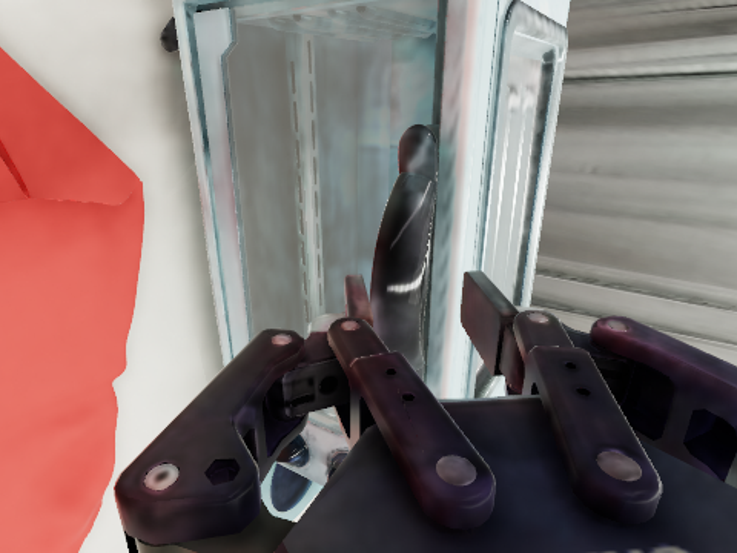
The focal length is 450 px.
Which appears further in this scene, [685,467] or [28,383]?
[28,383]

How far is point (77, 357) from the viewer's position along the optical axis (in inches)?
10.00

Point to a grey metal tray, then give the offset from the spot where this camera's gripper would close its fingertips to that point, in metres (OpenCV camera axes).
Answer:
(513, 88), offset (0.064, -0.112, 0.088)

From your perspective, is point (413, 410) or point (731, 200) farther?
point (731, 200)

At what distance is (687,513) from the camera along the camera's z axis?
2.90 inches

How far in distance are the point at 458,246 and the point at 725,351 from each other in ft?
4.777

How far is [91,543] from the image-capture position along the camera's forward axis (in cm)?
29.6

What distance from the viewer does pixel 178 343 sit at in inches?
13.04

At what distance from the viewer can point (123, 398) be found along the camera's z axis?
0.298m

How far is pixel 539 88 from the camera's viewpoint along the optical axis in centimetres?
31.7

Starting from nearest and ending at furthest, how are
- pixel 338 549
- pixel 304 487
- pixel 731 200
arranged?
1. pixel 338 549
2. pixel 304 487
3. pixel 731 200

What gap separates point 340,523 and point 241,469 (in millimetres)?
19

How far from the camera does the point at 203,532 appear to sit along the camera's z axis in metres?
0.072

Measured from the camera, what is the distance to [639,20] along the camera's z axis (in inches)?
63.45

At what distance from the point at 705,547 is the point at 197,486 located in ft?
0.248

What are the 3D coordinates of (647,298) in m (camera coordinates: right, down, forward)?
(0.861, 0.069, 1.483)

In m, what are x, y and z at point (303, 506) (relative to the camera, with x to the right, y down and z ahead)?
(-0.067, 0.230, 0.453)

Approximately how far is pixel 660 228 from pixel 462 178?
68.56 inches
